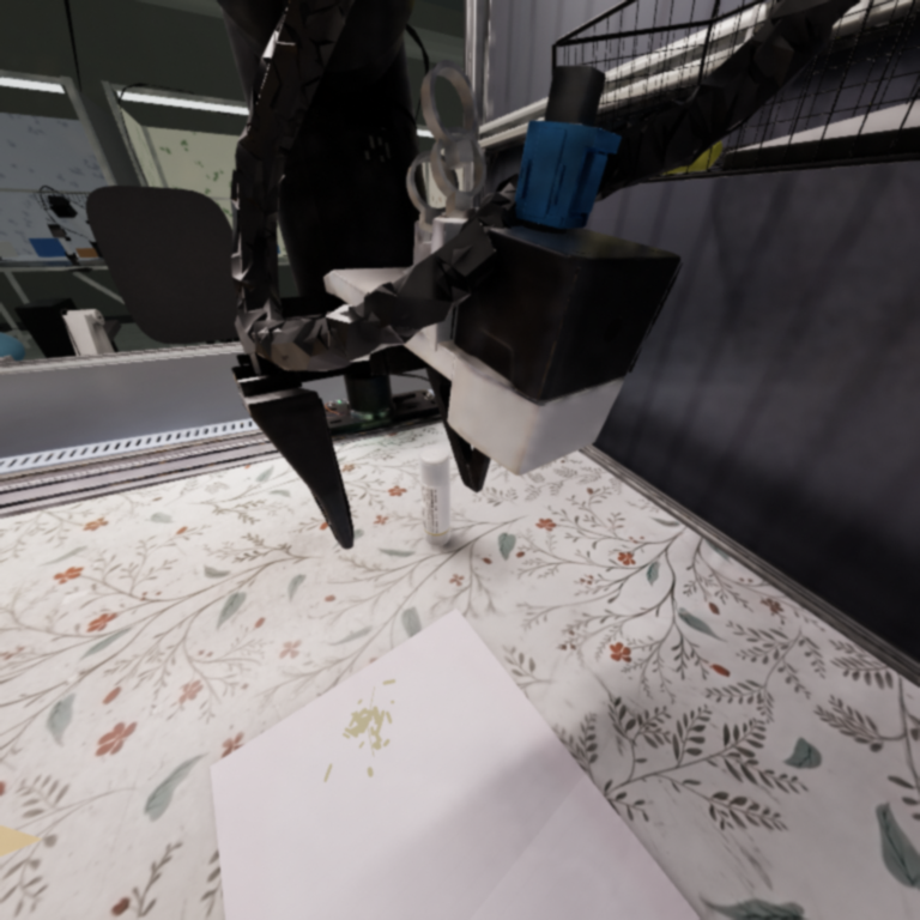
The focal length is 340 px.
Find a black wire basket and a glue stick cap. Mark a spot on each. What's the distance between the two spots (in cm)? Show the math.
Black wire basket: at (907, 158), depth: about 13.0 cm
Glue stick cap: at (439, 464), depth: about 26.4 cm
Offset across the image: about 21.8 cm
Depth offset = 26.4 - 13.0 = 13.4 cm
Straight-line distance = sqrt(offset across the image^2 + depth offset^2) = sqrt(21.8^2 + 13.4^2) = 25.6 cm
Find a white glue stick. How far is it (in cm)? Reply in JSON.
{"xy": [433, 497], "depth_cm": 28.2}
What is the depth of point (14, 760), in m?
0.187
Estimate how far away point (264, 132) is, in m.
0.081
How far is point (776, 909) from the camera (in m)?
0.148
